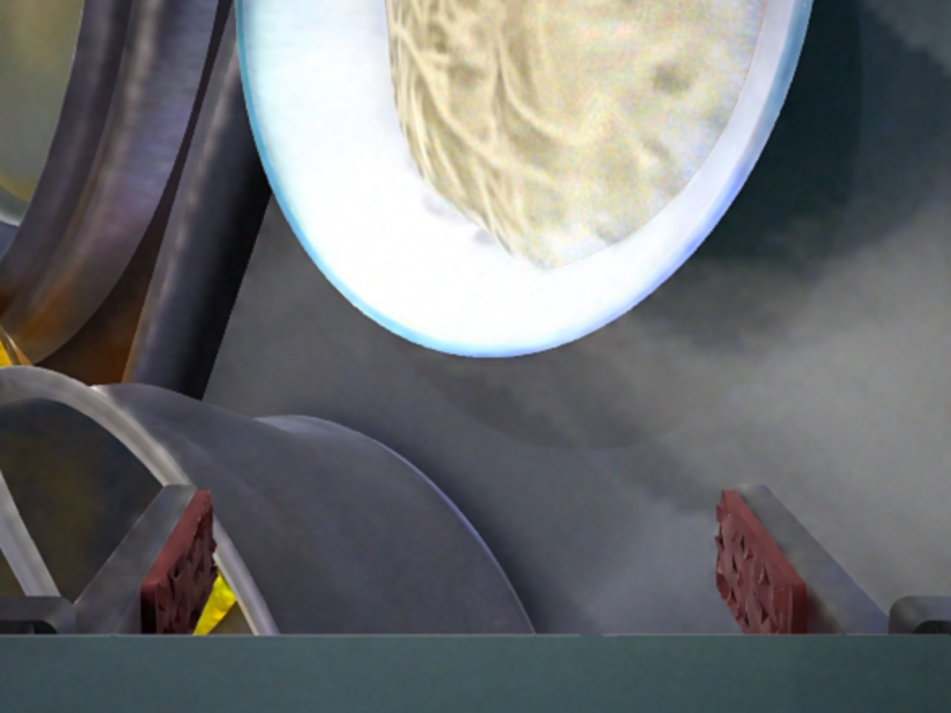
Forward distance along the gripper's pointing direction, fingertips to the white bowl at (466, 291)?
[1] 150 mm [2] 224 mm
[2] 224 mm
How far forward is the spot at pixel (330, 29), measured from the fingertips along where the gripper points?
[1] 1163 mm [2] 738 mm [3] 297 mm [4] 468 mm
[3] 297 mm
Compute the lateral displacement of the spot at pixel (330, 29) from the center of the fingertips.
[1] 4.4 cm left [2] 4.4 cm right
[1] 4.4 cm left
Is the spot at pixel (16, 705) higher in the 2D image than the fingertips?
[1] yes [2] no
[2] no
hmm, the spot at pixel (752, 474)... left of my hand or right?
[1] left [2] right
[2] right
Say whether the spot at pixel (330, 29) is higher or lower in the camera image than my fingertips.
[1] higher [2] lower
[1] higher
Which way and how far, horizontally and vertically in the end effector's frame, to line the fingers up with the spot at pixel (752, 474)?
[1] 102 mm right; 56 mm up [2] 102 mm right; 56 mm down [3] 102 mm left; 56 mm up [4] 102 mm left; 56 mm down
[2] 102 mm right; 56 mm down
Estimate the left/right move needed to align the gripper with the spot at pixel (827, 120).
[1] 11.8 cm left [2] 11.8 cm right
[2] 11.8 cm right
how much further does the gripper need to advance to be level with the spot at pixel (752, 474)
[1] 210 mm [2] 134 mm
[1] 210 mm
